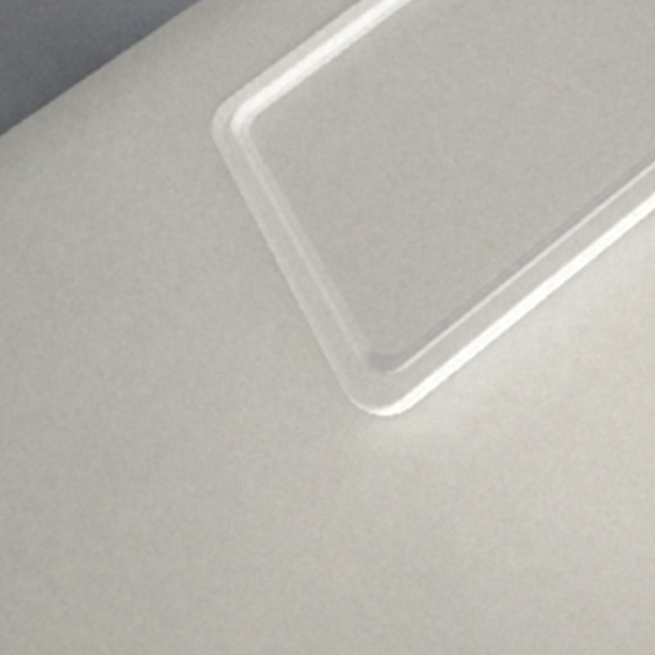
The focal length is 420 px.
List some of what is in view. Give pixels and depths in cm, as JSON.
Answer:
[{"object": "white lid", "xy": [389, 115], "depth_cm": 21.3}]

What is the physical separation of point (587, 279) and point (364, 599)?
6.01 inches

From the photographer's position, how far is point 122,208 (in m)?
0.301

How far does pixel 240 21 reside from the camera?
277 mm

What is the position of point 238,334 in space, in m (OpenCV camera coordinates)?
(-0.036, -0.006, 0.250)

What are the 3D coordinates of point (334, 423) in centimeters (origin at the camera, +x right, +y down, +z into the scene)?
(1.1, 3.4, 22.1)

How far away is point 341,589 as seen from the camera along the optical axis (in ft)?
0.707

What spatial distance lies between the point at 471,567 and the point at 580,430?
65 millimetres

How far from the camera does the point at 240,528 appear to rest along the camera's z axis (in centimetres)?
24.0

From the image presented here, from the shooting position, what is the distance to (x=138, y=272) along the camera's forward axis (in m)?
0.287

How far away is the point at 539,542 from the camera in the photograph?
6.98 inches

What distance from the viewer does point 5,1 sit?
10.89 inches

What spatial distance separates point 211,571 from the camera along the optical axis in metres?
0.245
